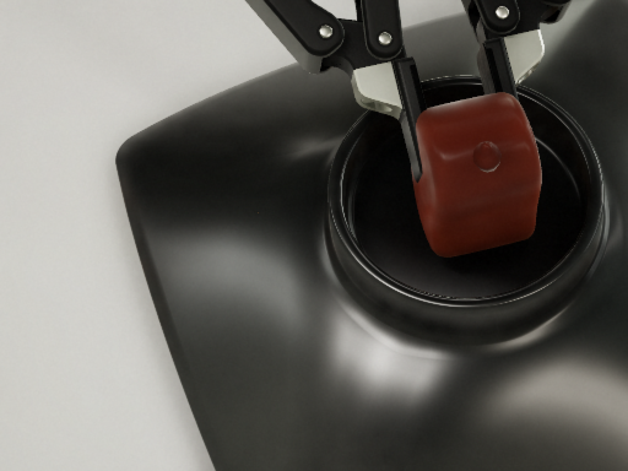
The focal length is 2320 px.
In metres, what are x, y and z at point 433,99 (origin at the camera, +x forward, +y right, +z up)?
(0.797, 0.041, 0.047)

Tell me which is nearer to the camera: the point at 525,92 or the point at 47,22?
the point at 525,92

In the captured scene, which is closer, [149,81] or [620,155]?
[620,155]

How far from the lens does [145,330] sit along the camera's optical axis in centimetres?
82.9

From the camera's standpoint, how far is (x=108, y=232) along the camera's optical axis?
2.790ft

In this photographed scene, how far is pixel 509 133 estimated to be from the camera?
71.9cm

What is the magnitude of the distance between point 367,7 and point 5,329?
189 millimetres

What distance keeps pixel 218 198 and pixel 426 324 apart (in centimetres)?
9.9

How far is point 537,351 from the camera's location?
2.507ft

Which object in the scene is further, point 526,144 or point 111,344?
point 111,344

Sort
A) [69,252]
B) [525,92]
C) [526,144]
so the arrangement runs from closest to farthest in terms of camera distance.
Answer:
[526,144] < [525,92] < [69,252]

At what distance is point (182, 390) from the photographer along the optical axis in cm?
81.5

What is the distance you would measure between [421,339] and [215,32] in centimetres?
18.6

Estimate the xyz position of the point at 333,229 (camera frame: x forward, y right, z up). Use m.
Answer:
(0.772, 0.006, 0.002)

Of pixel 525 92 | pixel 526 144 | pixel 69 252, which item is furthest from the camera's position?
pixel 69 252

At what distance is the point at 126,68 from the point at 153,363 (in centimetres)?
12.9

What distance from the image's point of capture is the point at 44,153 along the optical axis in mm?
870

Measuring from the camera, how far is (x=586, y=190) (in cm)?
77.6

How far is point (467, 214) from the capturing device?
73.4 cm

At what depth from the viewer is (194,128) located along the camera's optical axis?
84.9cm

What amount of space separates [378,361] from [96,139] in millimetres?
167

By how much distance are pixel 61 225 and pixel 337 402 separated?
145 millimetres

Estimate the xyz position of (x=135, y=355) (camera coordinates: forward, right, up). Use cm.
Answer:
(82.4, -6.3, -4.2)
